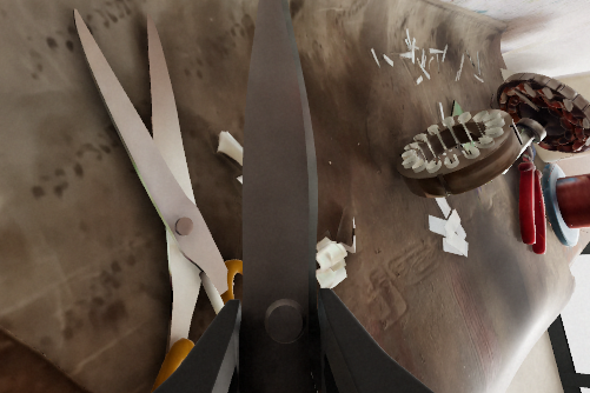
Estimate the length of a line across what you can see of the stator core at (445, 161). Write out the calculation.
True span ≈ 9.1 cm
Edge pixels: (404, 182), (515, 126)
Span in the image = sqrt((515 - 404)^2 + (182 - 126)^2) = 124 px
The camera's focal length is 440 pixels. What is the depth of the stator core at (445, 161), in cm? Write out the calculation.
Depth = focal length * true span / span in the image = 440 * 9.1 / 124 = 32.3 cm
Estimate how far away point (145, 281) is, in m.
0.205
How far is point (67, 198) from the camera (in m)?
0.190
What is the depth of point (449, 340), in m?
0.370
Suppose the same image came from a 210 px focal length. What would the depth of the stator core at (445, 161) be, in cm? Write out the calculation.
Depth = focal length * true span / span in the image = 210 * 9.1 / 124 = 15.4 cm
